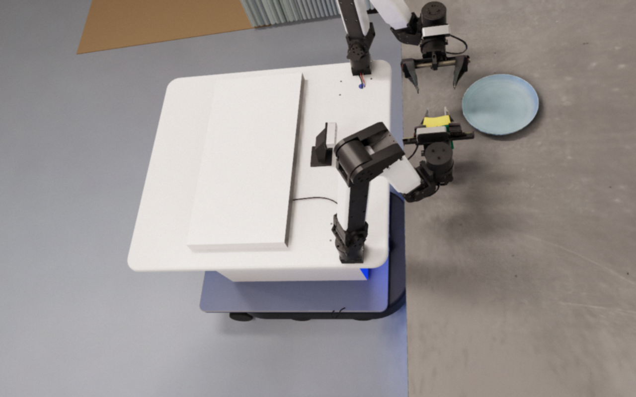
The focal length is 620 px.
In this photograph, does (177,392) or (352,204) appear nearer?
(352,204)

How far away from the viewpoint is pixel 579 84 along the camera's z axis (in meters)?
1.652

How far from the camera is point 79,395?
2.400 metres

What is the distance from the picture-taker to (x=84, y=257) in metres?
2.704

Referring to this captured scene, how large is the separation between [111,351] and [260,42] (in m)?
1.592

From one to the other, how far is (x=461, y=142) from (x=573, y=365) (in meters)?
0.625

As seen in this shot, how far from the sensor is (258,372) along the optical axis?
89.41 inches

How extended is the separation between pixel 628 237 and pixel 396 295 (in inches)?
34.72

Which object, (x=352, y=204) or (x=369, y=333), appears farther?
(x=369, y=333)

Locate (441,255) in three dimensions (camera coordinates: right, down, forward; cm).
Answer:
(30.2, 14.0, 151.7)

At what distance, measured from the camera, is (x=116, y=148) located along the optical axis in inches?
116.60

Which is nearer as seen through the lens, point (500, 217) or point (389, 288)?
point (500, 217)

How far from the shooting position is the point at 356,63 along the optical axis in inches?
70.54

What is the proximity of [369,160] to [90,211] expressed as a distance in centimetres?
196.8

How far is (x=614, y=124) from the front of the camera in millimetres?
1571

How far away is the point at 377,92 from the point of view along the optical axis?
180.0 cm

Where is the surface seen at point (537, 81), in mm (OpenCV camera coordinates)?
(596, -317, 1687)
